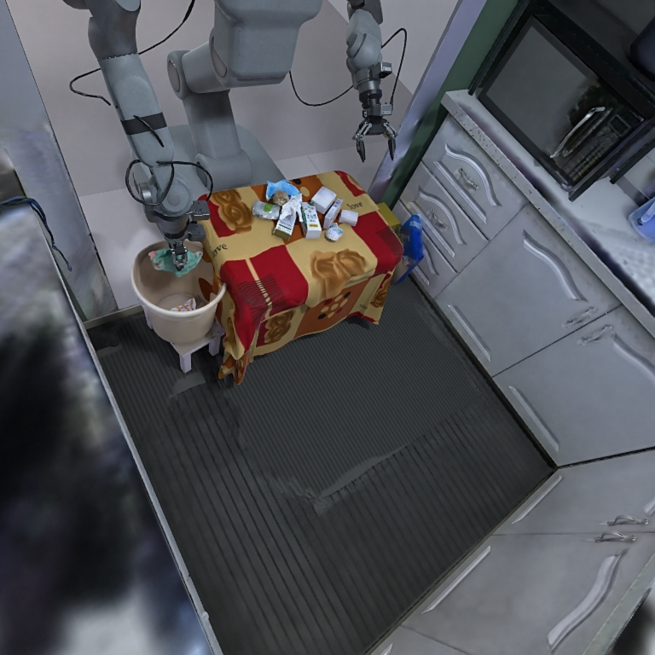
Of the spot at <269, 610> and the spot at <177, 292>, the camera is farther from the spot at <177, 292>.
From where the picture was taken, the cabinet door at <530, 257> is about 4.7 ft away.
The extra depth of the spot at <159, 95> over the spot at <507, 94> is 2.5 ft.
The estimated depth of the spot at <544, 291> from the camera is 4.7 ft.
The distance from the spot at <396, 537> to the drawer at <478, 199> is 4.3 ft.
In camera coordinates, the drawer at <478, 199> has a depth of 4.9 ft.
